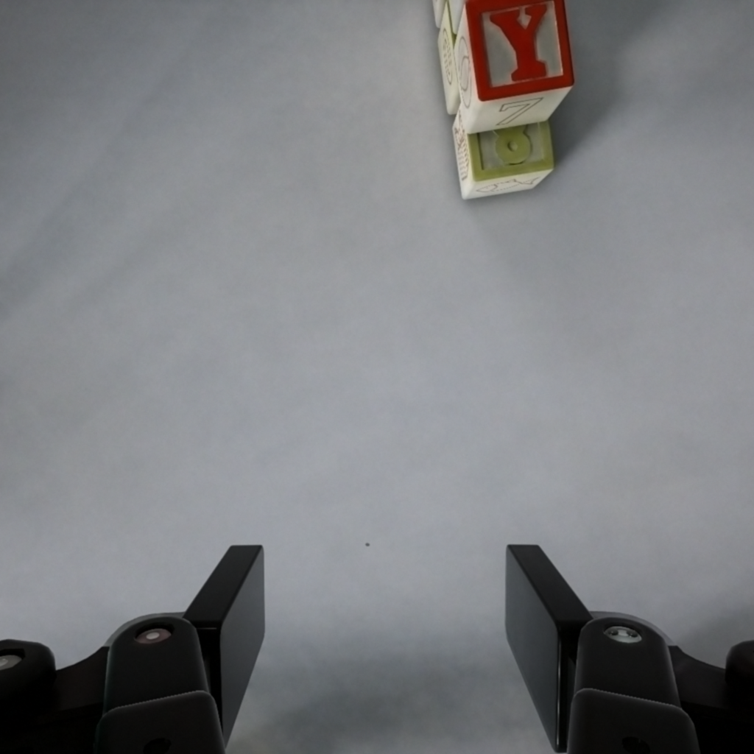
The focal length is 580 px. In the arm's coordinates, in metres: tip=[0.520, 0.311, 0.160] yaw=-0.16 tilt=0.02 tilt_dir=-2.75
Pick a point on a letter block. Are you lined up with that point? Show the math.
Letter block: at (481, 174)
Where the gripper would land: (386, 461)
Offset right in the image ≈ 0.035 m
Offset up in the image ≈ 0.112 m
Image right, in the arm's axes = (cos(yaw), sin(yaw)) = (cos(-0.16), sin(-0.16)) = (0.987, -0.159)
Image up, in the arm's axes = (-sin(yaw), cos(yaw)) = (0.159, 0.987)
Move = offset right × image right + offset up × image up = 0.035 × (0.987, -0.159) + 0.112 × (0.159, 0.987) = (0.052, 0.105) m
Target = tip + move = (0.520, 0.311) + (0.052, 0.105) = (0.572, 0.416) m
Distance to move = √(0.052² + 0.105²) = 0.117 m
Lined up (within 0.02 m)? 0.117 ≥ 0.02, so no
